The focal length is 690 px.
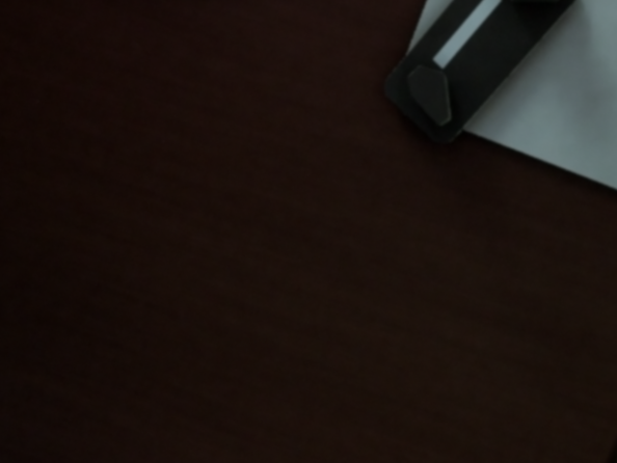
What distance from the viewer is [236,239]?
0.529 metres

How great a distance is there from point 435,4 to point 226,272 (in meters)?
0.245

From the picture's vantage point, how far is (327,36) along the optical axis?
0.499 m

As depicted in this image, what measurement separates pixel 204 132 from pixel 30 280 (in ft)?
0.616

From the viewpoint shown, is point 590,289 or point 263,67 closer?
point 590,289

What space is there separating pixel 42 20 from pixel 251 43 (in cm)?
16.2

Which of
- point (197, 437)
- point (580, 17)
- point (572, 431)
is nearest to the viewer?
point (580, 17)

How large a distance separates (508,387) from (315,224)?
0.187 m

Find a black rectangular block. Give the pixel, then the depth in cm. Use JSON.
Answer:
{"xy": [457, 77], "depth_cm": 46.1}

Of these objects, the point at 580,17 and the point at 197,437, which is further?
the point at 197,437

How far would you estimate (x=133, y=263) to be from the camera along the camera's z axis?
1.802 feet

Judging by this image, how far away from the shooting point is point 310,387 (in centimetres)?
53.0

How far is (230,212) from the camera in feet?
1.733

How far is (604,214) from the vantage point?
0.470m

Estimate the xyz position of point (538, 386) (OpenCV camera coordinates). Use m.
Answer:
(0.169, 0.114, 0.492)

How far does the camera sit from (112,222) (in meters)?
0.549

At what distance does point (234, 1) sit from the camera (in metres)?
0.511

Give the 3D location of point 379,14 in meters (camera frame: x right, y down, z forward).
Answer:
(0.050, -0.152, 0.489)
